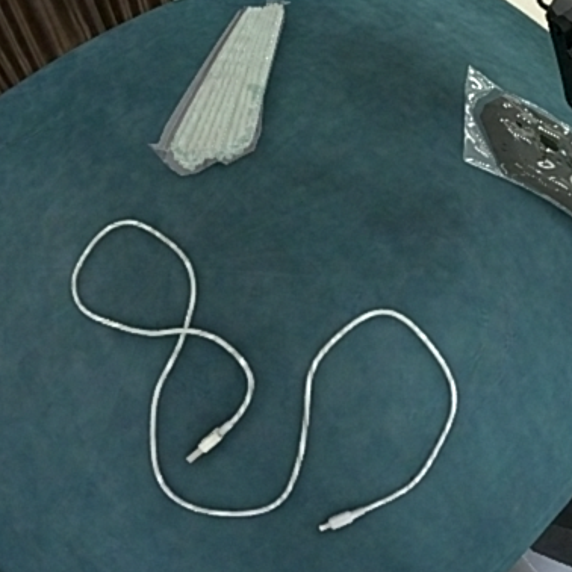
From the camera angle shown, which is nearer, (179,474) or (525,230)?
(179,474)

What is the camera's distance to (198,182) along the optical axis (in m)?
0.30

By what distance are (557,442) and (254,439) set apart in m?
0.24

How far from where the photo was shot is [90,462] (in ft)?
0.73

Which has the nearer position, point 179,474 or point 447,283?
point 179,474

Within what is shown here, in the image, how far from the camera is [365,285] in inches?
10.75

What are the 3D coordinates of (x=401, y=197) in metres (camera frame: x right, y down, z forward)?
(0.096, -0.073, 0.299)

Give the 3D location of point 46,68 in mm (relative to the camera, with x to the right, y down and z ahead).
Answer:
(-302, -273, 356)

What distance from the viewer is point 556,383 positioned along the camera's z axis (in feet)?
0.82

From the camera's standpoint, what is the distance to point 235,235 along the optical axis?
11.15 inches

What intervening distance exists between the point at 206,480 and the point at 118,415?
0.247 ft

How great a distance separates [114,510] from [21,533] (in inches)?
3.62

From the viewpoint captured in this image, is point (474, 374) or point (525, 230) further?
point (525, 230)

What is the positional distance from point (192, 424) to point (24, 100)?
410 millimetres

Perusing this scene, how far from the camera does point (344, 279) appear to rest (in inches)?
10.79

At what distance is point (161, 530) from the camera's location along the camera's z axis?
211mm

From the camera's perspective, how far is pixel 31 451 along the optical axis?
0.728 ft

